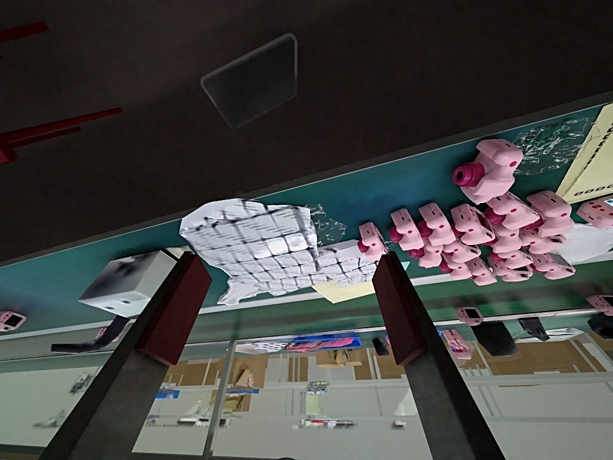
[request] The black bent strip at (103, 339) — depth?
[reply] 0.465 m.
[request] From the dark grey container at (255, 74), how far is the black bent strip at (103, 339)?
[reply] 1.022 m.
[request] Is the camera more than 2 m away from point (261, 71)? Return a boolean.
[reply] False
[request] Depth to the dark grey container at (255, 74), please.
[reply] 0.799 m.
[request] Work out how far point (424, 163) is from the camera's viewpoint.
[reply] 0.296 m.
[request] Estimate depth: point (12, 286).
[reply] 0.591 m.
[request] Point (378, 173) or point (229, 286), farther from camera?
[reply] Point (229, 286).
